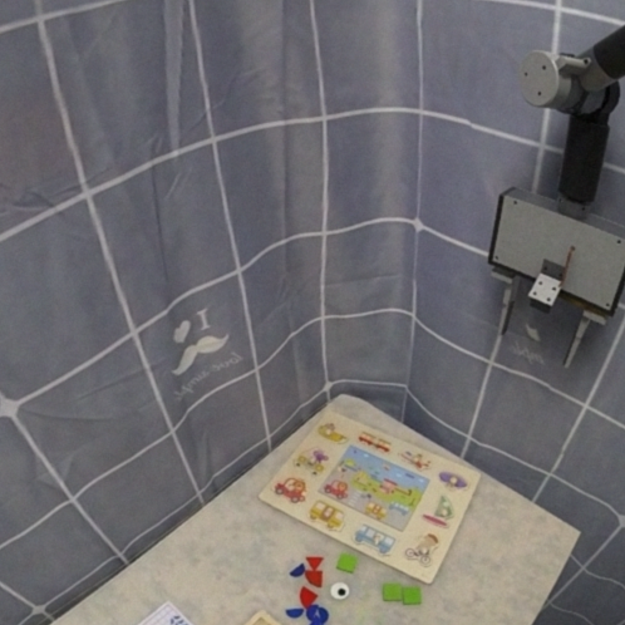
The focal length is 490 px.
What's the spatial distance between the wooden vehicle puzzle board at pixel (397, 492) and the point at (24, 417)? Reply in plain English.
54.3 cm or so.
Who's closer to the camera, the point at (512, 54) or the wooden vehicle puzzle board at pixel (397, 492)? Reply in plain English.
The closer one is the point at (512, 54).
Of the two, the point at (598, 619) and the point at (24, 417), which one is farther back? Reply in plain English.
The point at (598, 619) is the more distant one.
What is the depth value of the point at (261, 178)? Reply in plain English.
Close to 55.4 cm.
